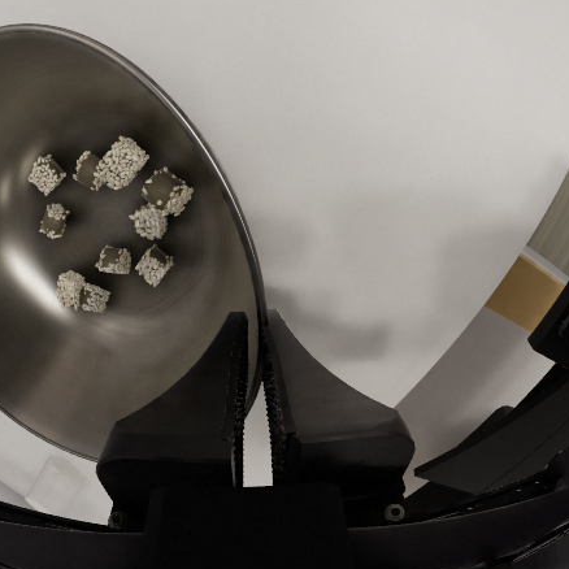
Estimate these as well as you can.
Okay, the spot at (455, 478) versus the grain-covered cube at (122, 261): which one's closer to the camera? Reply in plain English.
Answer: The grain-covered cube at (122, 261) is closest.
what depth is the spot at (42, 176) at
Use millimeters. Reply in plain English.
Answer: Its depth is about 158 millimetres.
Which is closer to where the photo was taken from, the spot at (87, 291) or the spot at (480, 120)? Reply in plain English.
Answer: The spot at (480, 120), I think.
